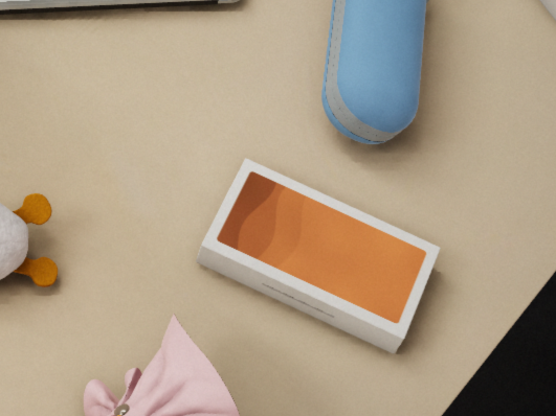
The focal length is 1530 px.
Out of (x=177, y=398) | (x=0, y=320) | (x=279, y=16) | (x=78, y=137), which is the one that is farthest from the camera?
(x=279, y=16)

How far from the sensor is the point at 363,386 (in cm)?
114.5

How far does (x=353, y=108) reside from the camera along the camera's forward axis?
120.4 cm

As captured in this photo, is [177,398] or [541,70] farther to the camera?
[541,70]

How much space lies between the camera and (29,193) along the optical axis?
3.831 ft

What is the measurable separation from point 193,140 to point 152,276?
13.0 cm

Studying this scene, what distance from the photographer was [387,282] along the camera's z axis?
116.0cm

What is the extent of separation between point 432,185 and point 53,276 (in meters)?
0.325

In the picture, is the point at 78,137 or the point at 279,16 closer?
the point at 78,137

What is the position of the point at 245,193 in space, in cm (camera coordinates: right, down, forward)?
(-2.5, -1.1, 117.4)

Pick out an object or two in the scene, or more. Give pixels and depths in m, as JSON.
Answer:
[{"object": "blue zipped case", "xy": [381, 17], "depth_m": 1.236}]

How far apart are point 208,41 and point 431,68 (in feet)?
0.636

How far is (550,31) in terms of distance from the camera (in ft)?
4.462

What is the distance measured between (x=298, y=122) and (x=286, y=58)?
6.5 centimetres

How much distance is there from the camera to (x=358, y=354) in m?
1.157

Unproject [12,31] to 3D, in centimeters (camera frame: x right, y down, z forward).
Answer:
(-21.7, -14.4, 124.0)

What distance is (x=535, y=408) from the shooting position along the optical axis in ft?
6.680

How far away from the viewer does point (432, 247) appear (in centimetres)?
118.5
